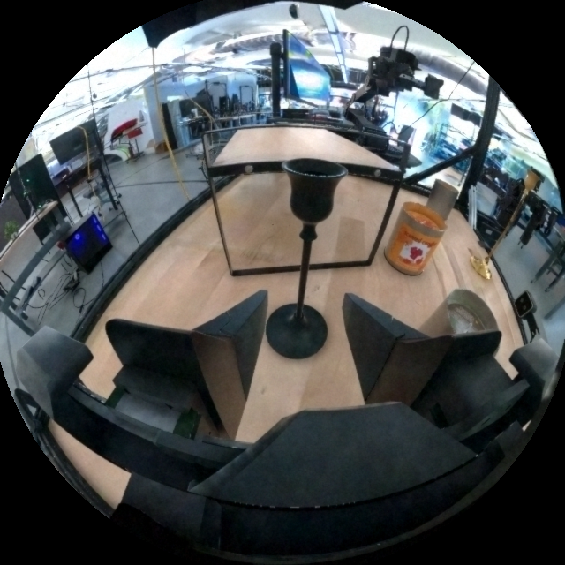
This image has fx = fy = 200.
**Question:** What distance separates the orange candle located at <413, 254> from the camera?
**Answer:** 242 mm

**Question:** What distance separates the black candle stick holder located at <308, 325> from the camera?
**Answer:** 203 mm

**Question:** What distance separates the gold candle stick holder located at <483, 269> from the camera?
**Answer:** 272 mm

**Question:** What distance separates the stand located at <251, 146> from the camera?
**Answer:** 208 mm

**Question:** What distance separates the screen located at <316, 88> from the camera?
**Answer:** 861 mm

